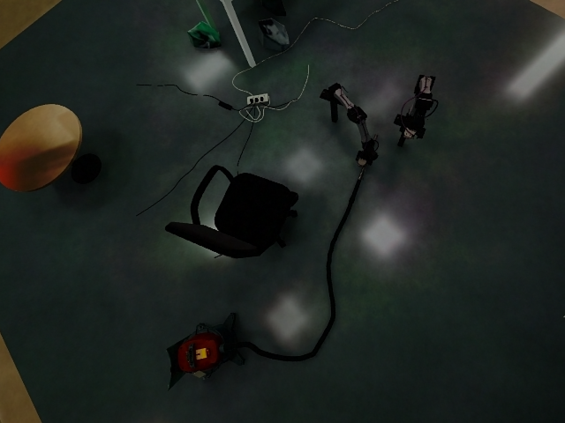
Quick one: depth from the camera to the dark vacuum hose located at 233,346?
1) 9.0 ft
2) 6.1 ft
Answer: 2) 6.1 ft
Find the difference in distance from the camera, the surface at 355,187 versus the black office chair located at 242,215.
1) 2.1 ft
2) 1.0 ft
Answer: 2) 1.0 ft
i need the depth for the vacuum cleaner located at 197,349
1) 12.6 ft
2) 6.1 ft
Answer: 2) 6.1 ft
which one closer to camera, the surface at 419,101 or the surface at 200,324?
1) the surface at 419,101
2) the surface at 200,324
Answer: 1) the surface at 419,101
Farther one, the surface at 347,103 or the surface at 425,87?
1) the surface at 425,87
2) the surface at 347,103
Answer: 2) the surface at 347,103
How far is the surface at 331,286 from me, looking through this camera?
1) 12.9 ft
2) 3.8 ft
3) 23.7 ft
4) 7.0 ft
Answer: 4) 7.0 ft
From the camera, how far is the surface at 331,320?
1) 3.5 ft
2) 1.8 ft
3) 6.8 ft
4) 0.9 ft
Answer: 3) 6.8 ft
